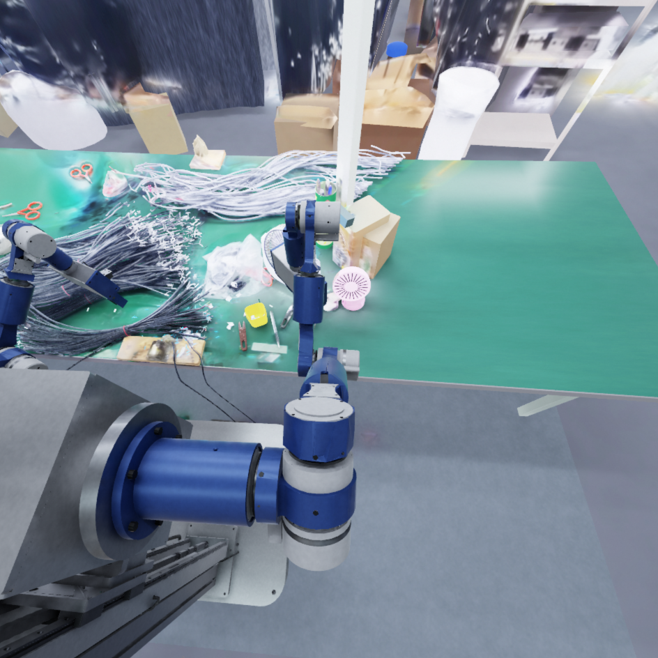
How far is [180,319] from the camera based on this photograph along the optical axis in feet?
2.92

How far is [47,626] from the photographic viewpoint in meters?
0.31

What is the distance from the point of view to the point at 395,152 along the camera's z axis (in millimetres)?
1288

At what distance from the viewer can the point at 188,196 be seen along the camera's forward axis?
1.08 metres

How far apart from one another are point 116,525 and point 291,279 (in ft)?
1.73

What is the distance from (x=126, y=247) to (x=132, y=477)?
0.88m

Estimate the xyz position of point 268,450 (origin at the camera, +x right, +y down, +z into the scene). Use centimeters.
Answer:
(-7.1, 12.9, 31.5)

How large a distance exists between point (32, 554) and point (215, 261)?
2.978 ft

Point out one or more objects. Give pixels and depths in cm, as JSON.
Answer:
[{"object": "small pink fan", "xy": [357, 281], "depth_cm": 86.7}, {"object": "clear plastic bag", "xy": [238, 258], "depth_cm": 96.8}]

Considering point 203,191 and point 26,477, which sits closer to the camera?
point 26,477

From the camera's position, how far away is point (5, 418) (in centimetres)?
25.2

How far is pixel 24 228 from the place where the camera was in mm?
562

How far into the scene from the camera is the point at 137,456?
280mm

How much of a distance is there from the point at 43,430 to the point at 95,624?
1.095 feet

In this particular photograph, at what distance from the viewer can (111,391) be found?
12.06 inches

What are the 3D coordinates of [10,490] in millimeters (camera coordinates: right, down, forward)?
(-272, 135, 225)

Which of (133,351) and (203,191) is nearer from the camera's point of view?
(133,351)
